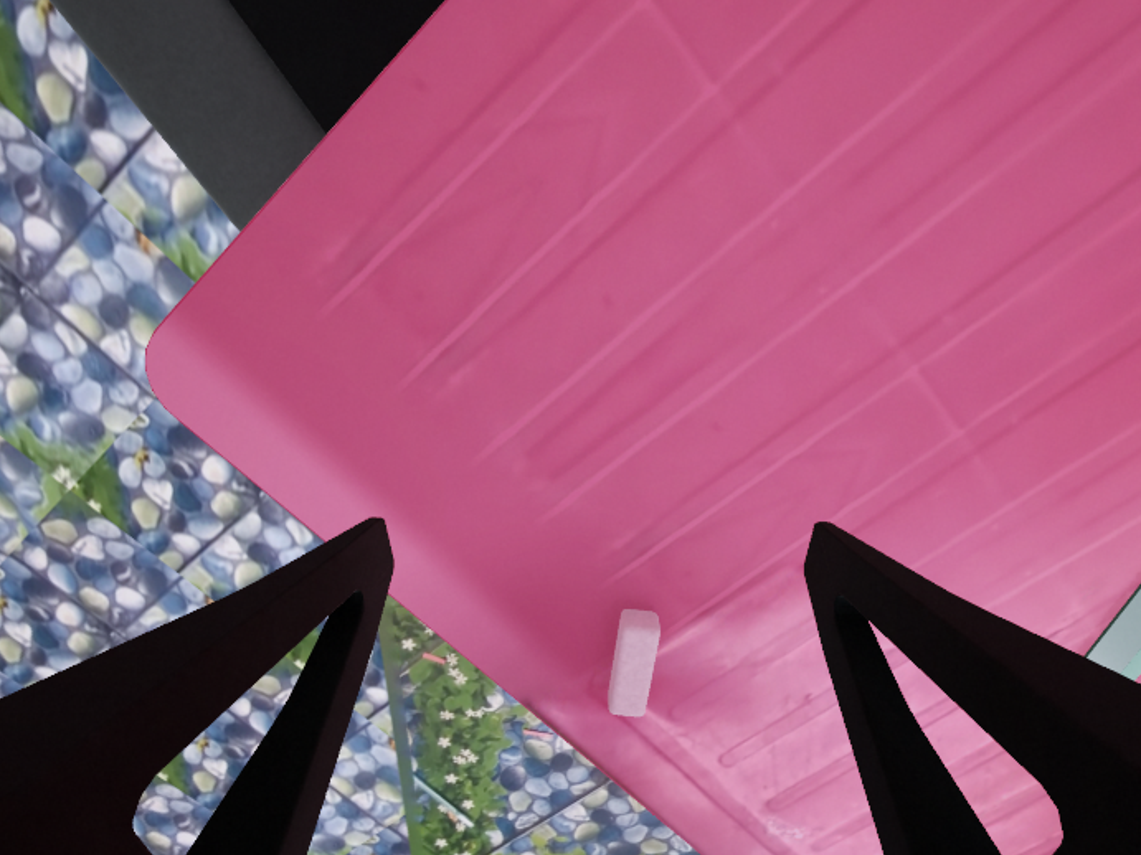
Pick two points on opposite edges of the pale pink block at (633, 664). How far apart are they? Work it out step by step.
Physical span ≈ 5.0 cm
Endpoints: (625, 716), (642, 610)
Span in pixels = √((642 − 625)² + (716 − 610)²) = 107 px
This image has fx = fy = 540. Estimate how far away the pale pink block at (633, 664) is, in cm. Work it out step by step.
Distance from the camera = focal length × physical span / span in pixels = 540 × 5.0 / 107 = 25.2 cm
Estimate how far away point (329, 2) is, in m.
0.43
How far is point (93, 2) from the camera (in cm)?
43.5
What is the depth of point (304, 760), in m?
0.09
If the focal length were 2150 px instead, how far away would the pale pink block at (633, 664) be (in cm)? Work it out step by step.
Distance from the camera = focal length × physical span / span in pixels = 2150 × 5.0 / 107 = 100.5 cm
